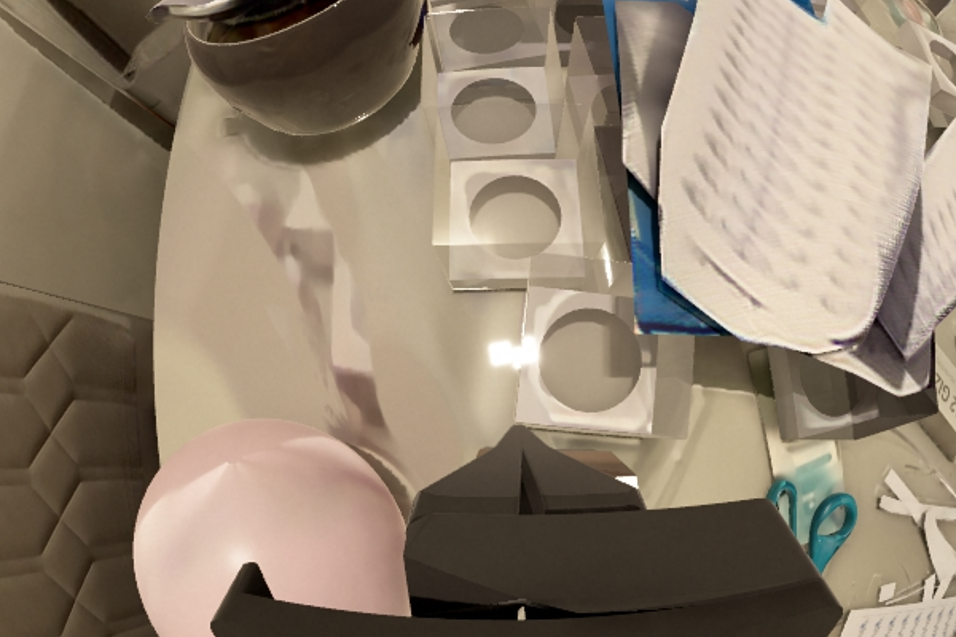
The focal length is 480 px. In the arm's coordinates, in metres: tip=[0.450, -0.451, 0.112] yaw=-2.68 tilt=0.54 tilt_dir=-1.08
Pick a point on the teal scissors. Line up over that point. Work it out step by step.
Teal scissors: pixel (832, 543)
Going straight down, the gripper lands at: (514, 427)
Offset right in the image ≈ 0.253 m
Offset up in the image ≈ -0.105 m
Image right, in the arm's axes = (cos(yaw), sin(yaw)) = (cos(-2.68), sin(-2.68)) = (-0.895, -0.445)
Image up, in the arm's axes = (-sin(yaw), cos(yaw)) = (0.445, -0.895)
Move = offset right × image right + offset up × image up = 0.253 × (-0.895, -0.445) + (-0.105) × (0.445, -0.895) = (-0.273, -0.019) m
Goal = tip + move = (0.450, -0.451) + (-0.273, -0.019) = (0.177, -0.470) m
Distance to move = √((-0.273)² + (-0.019)²) = 0.274 m
Lined up to begin with (within 0.02 m)? 0.274 ≥ 0.02, so no
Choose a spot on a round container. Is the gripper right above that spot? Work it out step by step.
Round container: pixel (335, 35)
Going straight down, the gripper lands at: (514, 427)
Offset right in the image ≈ -0.110 m
Offset up in the image ≈ 0.231 m
Image right, in the arm's axes = (cos(yaw), sin(yaw)) = (cos(-2.68), sin(-2.68)) = (-0.895, -0.445)
Image up, in the arm's axes = (-sin(yaw), cos(yaw)) = (0.445, -0.895)
Move = offset right × image right + offset up × image up = -0.110 × (-0.895, -0.445) + 0.231 × (0.445, -0.895) = (0.201, -0.158) m
Goal = tip + move = (0.450, -0.451) + (0.201, -0.158) = (0.651, -0.609) m
Distance to move = √(0.201² + (-0.158)²) = 0.256 m
Lined up (within 0.02 m)? 0.256 ≥ 0.02, so no
